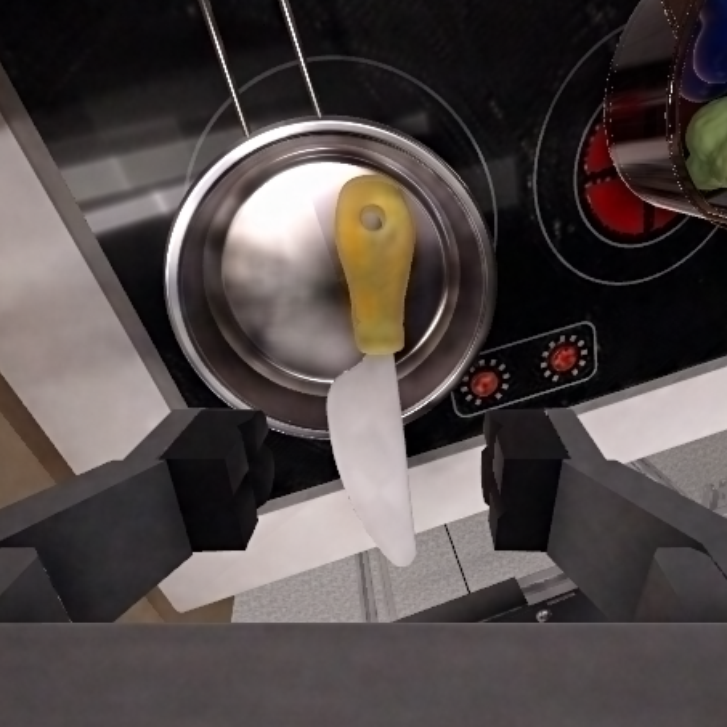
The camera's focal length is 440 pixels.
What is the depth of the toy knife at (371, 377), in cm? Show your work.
Physical size: about 12.2 cm
Edge pixels: (370, 175), (372, 540)
Size in pixels = sqrt((372 - 370)^2 + (540 - 175)^2) = 365 px
Distance = focal length * physical size / size in pixels = 440 * 12.2 / 365 = 14.7 cm
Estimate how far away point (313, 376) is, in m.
0.17
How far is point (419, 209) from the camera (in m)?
0.15
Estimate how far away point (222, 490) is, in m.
0.07
